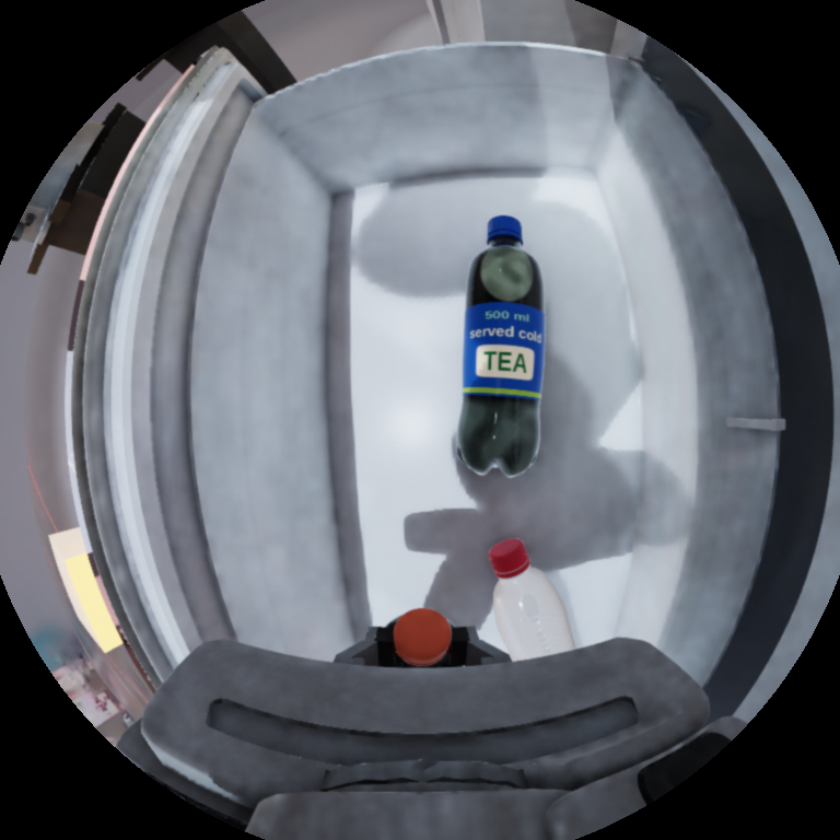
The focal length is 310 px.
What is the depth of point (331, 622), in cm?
26.2
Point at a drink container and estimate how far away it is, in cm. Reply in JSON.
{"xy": [505, 410], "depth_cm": 19.8}
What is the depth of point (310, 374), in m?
0.265
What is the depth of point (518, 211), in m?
0.247
